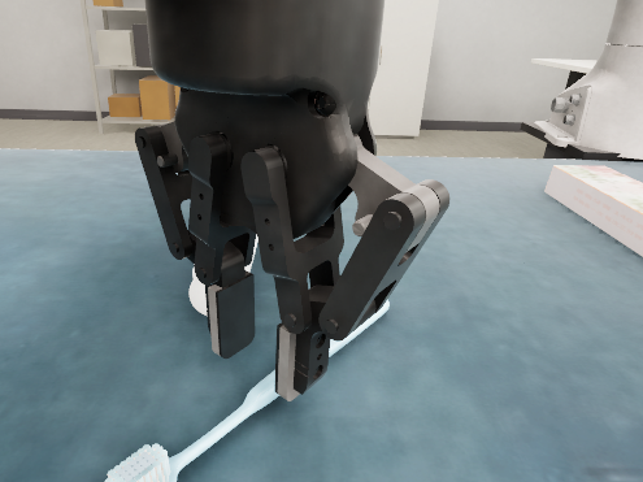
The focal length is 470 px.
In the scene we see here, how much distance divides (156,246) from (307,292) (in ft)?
0.747

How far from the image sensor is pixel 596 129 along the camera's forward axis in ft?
2.224

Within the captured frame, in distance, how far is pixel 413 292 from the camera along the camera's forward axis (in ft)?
1.050

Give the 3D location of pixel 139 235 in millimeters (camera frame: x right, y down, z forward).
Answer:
(-149, -4, 372)

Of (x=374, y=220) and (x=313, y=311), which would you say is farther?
(x=313, y=311)

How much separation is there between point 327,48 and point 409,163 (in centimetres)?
49.9

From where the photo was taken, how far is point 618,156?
666 millimetres

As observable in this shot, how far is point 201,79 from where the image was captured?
4.93 inches

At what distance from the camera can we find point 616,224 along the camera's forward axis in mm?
422

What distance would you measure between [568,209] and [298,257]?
16.24 inches

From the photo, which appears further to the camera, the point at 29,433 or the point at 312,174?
the point at 29,433

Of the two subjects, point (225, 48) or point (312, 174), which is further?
point (312, 174)

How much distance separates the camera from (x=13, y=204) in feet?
1.358

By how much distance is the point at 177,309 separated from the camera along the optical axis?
28.3cm

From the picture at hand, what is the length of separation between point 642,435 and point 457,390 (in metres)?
0.080

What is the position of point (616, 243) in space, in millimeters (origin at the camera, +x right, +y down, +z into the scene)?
(250, 2, 415)

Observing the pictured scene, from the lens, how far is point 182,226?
0.200 meters
